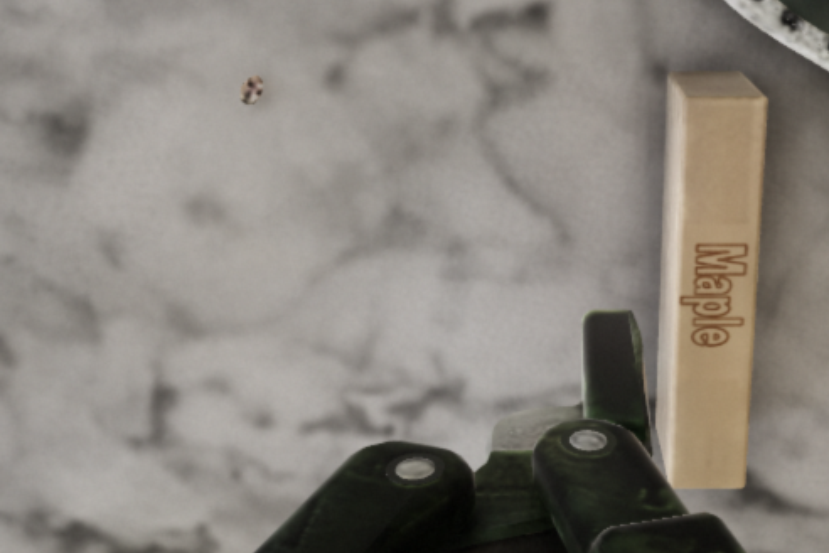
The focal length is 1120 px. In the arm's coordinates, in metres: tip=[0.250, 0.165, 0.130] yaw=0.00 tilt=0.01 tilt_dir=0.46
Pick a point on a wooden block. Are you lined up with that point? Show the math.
Wooden block: pixel (730, 142)
Spot straight below the gripper: (717, 284)
Gap right in the image ~ 0.001 m
Gap up in the image ~ 0.026 m
Image right, in the arm's axes = (cos(yaw), sin(yaw)) = (cos(0.00), sin(0.00)) = (1.000, 0.000)
Image up, in the arm's axes = (-sin(yaw), cos(yaw)) = (0.000, 1.000)
Move = gap right * image right + gap up * image up = 0.001 * (1.000, 0.000) + 0.026 * (0.000, 1.000) = (0.001, 0.026) m
New position = tip + move = (0.250, 0.165) + (0.001, 0.026) = (0.251, 0.191) m
Length of the move = sqrt(0.001**2 + 0.026**2) = 0.026 m
Lined up (within 0.02 m)? 0.026 >= 0.02, so no
